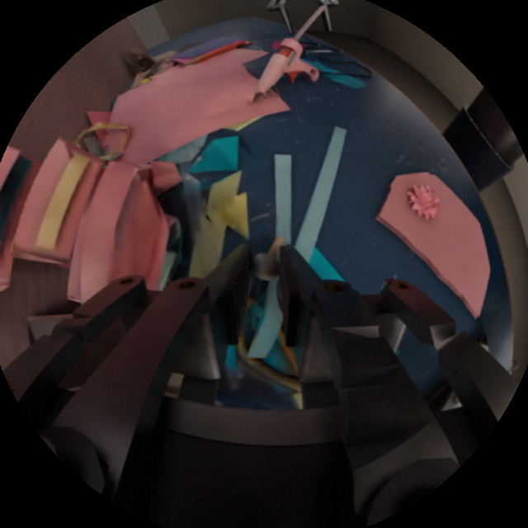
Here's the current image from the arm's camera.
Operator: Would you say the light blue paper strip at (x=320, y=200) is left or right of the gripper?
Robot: right
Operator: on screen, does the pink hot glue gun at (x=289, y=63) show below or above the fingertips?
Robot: Above.
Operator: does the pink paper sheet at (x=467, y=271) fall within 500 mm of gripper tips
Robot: Yes.
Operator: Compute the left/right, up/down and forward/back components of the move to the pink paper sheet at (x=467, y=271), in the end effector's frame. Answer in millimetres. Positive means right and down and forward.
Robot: [252, 20, 38]
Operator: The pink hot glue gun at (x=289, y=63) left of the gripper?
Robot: No.
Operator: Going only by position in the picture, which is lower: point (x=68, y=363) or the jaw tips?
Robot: Point (x=68, y=363).
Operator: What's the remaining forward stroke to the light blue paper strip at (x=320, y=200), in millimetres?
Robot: 88
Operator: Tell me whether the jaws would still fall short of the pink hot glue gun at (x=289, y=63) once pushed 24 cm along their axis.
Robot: No.
